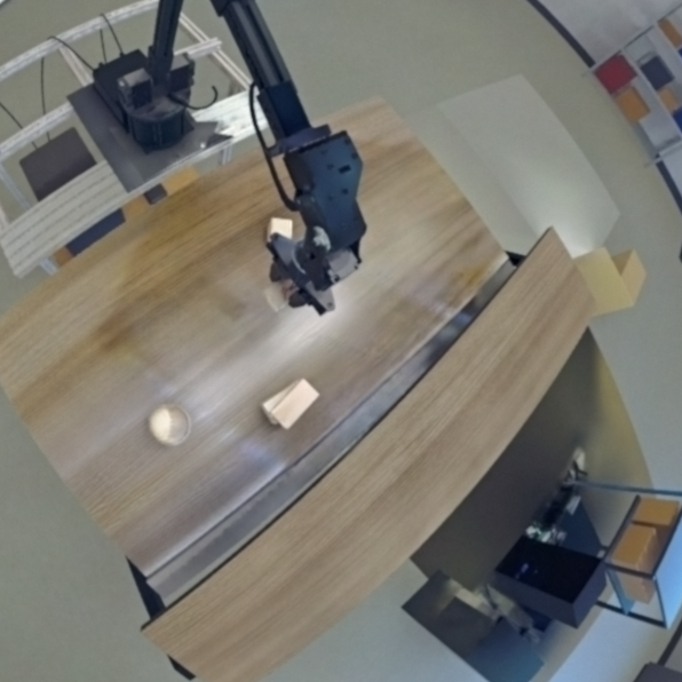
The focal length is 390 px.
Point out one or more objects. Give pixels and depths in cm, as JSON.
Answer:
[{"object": "egg", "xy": [171, 426], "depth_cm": 38.6}, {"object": "flat block", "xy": [307, 394], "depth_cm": 47.8}]

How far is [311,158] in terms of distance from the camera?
255mm

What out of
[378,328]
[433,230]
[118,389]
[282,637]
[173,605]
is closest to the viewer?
[173,605]

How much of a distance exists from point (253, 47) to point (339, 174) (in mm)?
115

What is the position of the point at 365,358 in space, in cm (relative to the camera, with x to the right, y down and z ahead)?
(3.5, 2.5, 56.2)

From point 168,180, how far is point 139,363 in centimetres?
81.6

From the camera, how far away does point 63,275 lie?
42.9 centimetres

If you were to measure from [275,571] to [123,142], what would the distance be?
60.5cm

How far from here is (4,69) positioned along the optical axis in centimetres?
40.1

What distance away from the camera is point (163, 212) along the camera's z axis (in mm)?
489

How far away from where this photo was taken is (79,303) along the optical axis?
17.06 inches

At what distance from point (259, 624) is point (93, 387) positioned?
347 millimetres

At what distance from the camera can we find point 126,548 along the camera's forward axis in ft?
1.337

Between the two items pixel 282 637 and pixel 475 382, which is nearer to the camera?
pixel 282 637

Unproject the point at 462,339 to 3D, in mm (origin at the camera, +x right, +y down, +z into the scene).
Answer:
(151, -2, 469)

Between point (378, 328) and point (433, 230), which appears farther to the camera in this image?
point (433, 230)

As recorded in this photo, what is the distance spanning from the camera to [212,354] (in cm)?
48.8

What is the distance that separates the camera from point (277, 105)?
0.779ft
